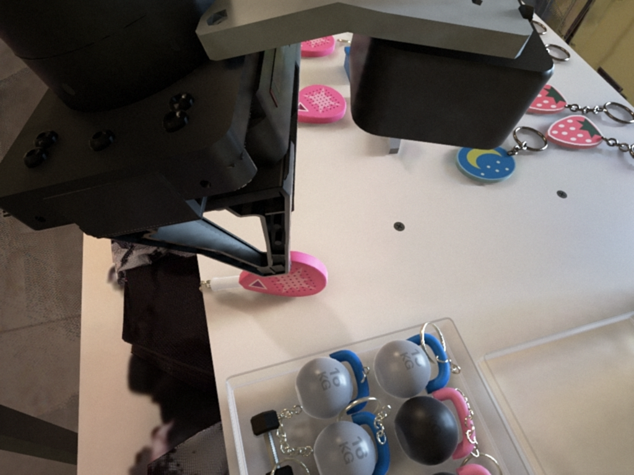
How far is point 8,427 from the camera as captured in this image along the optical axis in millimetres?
621

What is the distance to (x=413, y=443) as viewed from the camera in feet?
0.595

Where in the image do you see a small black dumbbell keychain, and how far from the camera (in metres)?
[265,422], 0.188 metres

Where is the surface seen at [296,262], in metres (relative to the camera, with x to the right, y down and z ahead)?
(-0.010, 0.013, 0.209)

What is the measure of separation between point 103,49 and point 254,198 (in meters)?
0.047

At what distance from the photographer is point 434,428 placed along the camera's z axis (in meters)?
0.180

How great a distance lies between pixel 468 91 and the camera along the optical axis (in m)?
0.089

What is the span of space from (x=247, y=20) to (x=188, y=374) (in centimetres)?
55.1

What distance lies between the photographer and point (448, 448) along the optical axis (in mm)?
180

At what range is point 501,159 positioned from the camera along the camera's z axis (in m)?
0.321

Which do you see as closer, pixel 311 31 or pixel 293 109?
pixel 311 31

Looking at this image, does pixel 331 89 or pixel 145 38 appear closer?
pixel 145 38

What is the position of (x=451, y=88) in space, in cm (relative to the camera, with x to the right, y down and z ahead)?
(3.0, -3.3, 8.9)

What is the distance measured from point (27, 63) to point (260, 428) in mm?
166

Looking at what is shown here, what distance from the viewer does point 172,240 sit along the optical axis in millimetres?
138

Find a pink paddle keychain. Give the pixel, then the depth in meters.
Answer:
(304,274), 0.219 meters

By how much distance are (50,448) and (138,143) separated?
34.94 inches

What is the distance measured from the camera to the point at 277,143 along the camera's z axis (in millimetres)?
105
